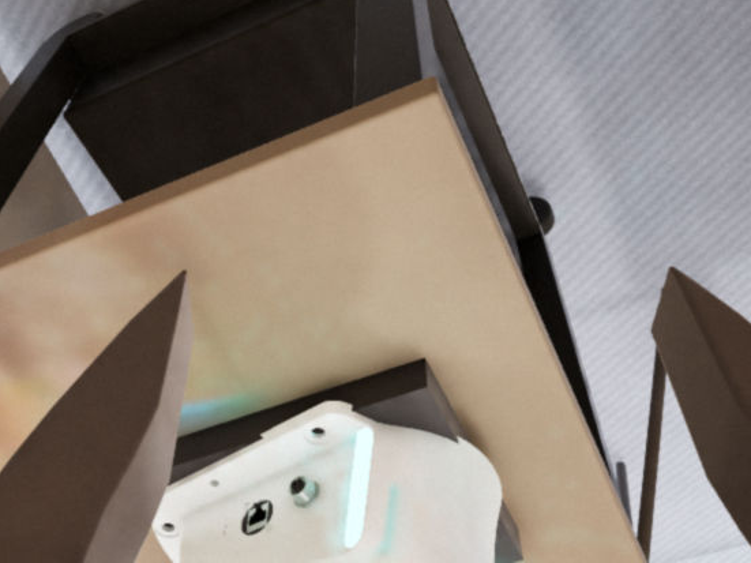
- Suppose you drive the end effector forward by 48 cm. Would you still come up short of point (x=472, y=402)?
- No.
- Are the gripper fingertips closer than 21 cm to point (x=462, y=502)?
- No.
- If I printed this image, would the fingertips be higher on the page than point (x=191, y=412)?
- Yes.
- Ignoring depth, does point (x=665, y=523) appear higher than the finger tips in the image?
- No.
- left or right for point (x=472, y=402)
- Right.
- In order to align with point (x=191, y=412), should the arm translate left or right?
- Left.
